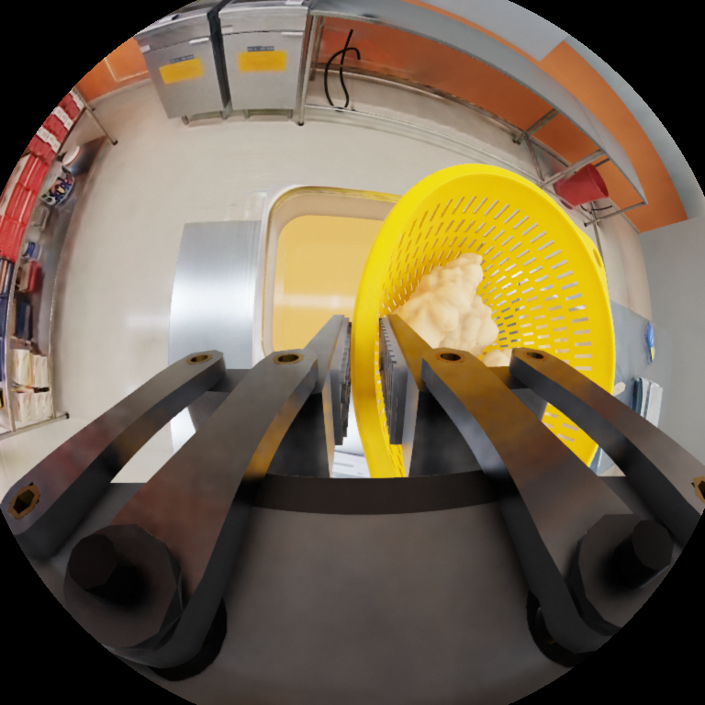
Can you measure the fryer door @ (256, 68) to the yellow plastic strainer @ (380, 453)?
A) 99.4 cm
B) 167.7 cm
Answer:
B
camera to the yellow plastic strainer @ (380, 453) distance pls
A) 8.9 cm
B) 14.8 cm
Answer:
A
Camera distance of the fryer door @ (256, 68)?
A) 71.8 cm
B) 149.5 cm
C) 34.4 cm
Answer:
A
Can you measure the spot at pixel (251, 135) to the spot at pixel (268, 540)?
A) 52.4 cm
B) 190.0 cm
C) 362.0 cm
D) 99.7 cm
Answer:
B
